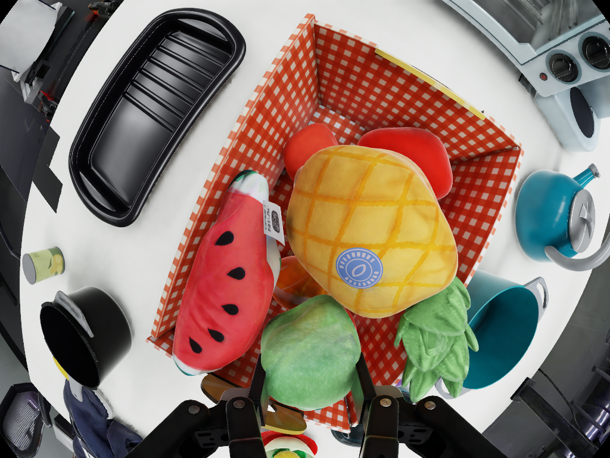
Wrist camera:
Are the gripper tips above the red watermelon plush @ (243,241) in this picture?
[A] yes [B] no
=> B
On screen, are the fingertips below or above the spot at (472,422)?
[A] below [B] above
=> B
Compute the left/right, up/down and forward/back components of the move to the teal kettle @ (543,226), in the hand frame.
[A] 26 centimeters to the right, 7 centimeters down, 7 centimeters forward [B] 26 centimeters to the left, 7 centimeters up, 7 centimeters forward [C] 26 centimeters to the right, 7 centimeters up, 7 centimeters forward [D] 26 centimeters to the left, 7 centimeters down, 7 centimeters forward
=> C
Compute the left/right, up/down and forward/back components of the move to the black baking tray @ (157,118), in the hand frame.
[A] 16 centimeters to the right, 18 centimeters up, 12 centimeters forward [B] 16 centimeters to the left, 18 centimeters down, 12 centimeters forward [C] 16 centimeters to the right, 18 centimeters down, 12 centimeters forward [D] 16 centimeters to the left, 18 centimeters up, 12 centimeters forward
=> D
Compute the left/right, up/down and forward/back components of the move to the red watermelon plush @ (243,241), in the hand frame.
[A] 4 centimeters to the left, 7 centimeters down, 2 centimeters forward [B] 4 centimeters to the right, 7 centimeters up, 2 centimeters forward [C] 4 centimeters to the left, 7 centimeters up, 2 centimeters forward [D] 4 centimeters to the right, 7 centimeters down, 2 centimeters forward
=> C
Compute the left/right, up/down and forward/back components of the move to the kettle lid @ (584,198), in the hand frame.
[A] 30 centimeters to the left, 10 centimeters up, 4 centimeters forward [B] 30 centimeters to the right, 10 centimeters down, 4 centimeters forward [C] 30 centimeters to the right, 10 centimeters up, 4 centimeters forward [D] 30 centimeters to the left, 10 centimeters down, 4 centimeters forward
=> C
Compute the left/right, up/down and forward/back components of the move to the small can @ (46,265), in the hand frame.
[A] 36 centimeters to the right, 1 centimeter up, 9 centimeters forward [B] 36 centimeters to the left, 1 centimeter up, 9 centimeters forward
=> B
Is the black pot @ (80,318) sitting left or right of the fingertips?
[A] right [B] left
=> B
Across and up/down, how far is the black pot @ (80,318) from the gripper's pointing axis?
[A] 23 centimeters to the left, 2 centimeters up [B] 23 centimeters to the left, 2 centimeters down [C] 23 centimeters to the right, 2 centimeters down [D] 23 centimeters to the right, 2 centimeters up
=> B
